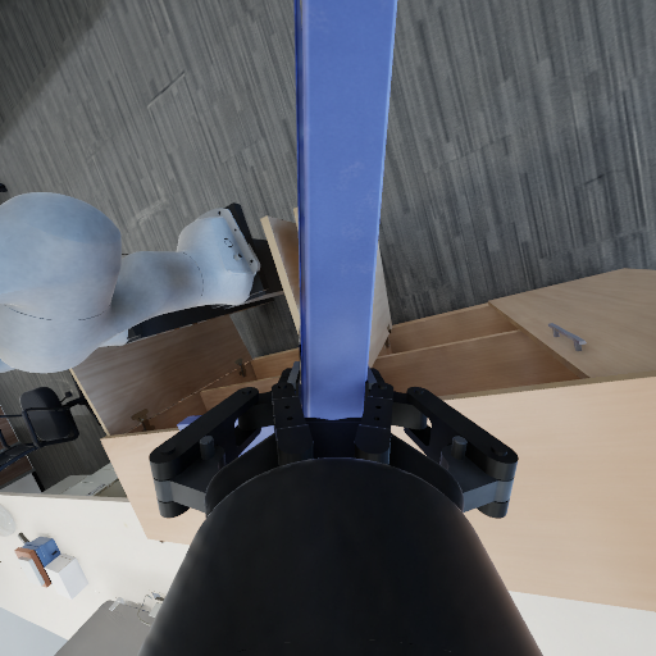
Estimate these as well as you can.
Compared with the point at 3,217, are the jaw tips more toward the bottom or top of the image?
bottom
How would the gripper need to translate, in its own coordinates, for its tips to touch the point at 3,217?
left 32.4 cm / up 12.1 cm / forward 10.9 cm
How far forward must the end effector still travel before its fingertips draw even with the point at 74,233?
around 12.7 cm
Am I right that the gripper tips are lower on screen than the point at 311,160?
yes
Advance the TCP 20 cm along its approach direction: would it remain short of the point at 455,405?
yes
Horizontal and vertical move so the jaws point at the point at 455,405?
right 22.3 cm / down 16.8 cm
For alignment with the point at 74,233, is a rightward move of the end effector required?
no
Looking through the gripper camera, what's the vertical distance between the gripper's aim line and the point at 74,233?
up 10.7 cm
